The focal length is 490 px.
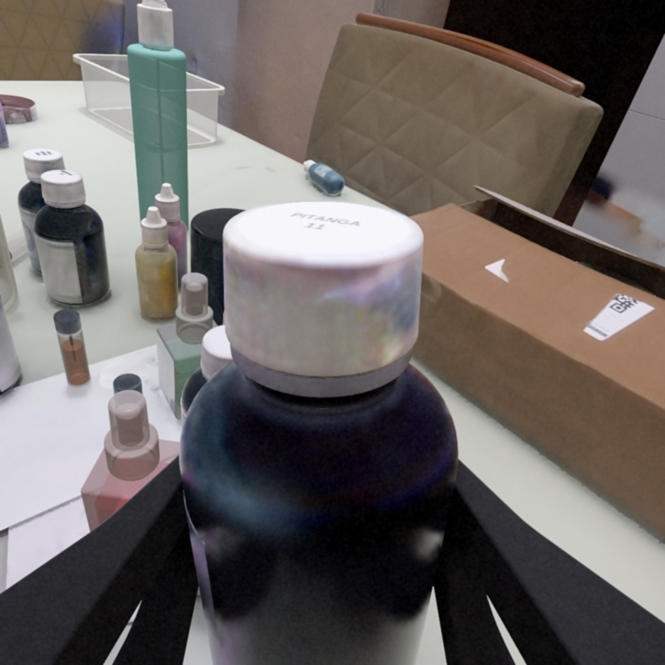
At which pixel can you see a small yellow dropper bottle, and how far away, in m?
[150,269], 0.371 m

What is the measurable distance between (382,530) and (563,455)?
314mm

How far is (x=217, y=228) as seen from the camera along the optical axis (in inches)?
13.65

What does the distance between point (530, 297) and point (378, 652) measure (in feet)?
1.040

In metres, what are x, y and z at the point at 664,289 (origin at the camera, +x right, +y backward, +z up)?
(0.313, -0.459, 0.040)

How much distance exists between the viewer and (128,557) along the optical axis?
0.211 feet

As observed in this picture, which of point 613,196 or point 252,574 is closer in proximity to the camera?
point 252,574

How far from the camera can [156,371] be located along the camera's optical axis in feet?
1.152

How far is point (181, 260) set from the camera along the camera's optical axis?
0.427 m

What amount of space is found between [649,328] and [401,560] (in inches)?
13.26

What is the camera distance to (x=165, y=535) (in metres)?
0.078

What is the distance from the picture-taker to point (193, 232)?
0.343 metres

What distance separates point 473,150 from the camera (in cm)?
65.7

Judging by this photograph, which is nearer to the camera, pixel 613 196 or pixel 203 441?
pixel 203 441

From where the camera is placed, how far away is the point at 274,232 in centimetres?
6.3

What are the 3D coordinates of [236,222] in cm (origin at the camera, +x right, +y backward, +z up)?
(-1.3, -6.7, 1.5)

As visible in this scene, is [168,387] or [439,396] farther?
[168,387]

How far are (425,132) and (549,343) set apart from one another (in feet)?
1.591

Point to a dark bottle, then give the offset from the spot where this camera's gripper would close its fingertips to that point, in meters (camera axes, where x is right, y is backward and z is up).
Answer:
(79, 274), offset (-0.194, -0.271, 0.074)
